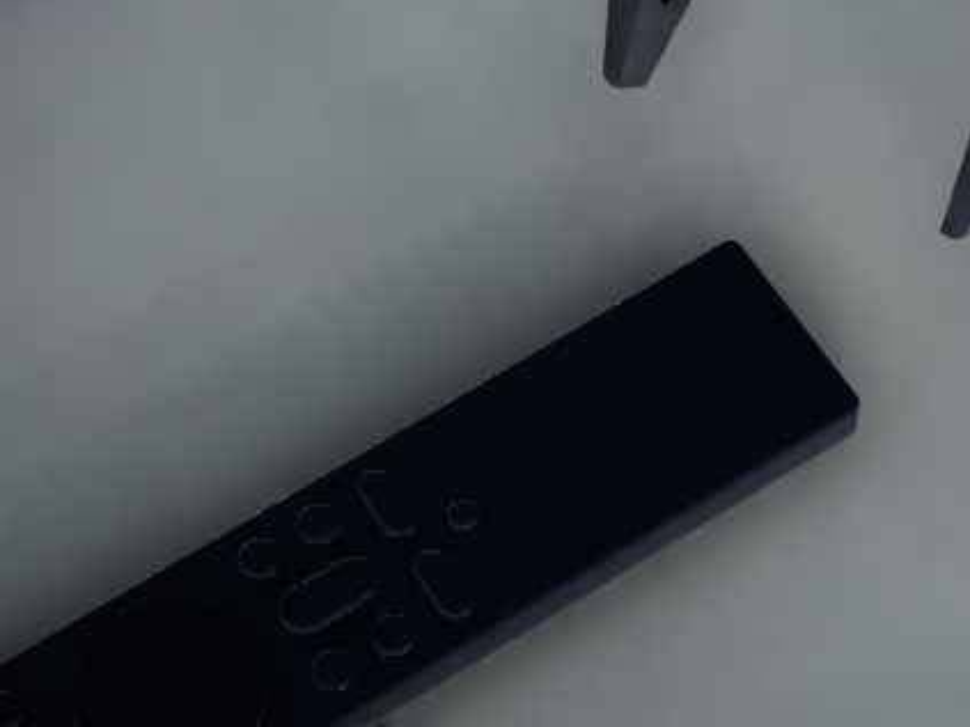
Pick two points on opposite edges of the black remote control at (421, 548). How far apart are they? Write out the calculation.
Physical size ≈ 3.9 cm
Edges: (364, 450), (486, 658)
Size in the image = sqrt((486 - 364)^2 + (658 - 450)^2) = 241 px
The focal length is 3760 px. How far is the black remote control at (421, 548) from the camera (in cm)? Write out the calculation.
Depth = focal length * physical size / size in the image = 3760 * 3.9 / 241 = 60.8 cm
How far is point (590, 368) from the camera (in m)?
0.614
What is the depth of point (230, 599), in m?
0.595
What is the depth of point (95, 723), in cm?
58.4
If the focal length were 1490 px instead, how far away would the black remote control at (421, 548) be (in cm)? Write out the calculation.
Depth = focal length * physical size / size in the image = 1490 * 3.9 / 241 = 24.1 cm
